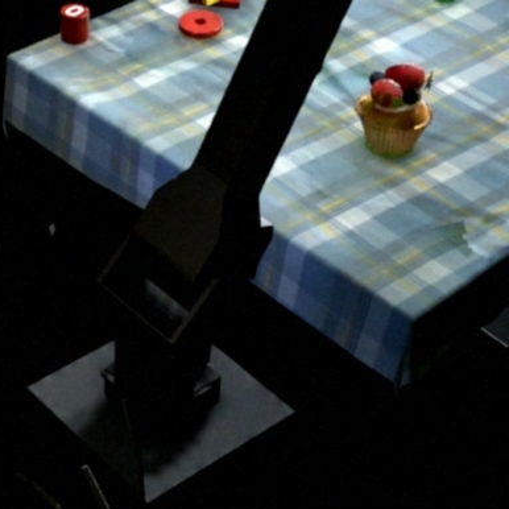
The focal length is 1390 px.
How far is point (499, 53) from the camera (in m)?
1.38
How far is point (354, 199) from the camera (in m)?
1.20
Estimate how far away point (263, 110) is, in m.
0.88
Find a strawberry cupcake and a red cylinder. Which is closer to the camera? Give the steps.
Strawberry cupcake: at (398, 131), depth: about 121.3 cm
Red cylinder: at (78, 17), depth: about 136.2 cm
Comparison: 121.3 < 136.2
Answer: strawberry cupcake
